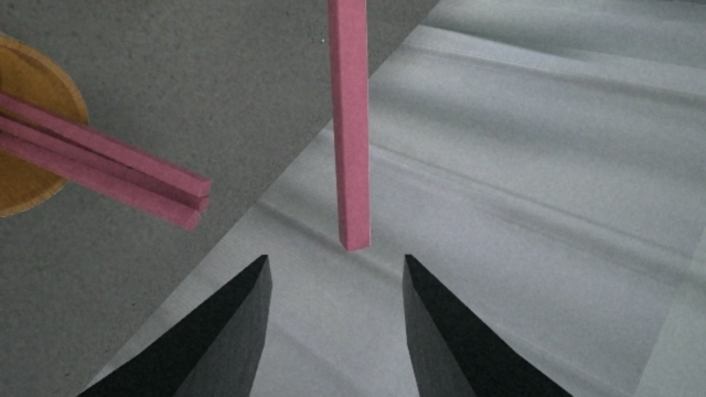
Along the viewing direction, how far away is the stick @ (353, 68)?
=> The stick @ (353, 68) lies at roughly 11.5 cm from the camera.
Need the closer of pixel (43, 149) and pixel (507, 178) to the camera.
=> Of the two, pixel (43, 149) and pixel (507, 178), the one nearest the camera is pixel (43, 149).
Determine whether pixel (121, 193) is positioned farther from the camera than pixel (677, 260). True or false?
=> false
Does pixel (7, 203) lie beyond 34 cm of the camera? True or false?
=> false
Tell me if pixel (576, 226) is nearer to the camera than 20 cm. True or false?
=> false
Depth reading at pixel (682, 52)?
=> The depth of pixel (682, 52) is 51.3 cm.
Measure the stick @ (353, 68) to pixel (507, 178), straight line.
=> Taking depth into account, the stick @ (353, 68) and pixel (507, 178) are 38.3 cm apart.
